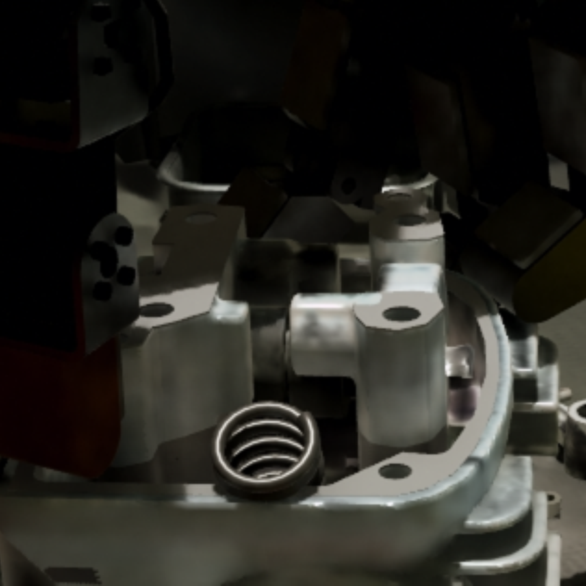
width of the dark valve spring in scene ... 2.3 centimeters.
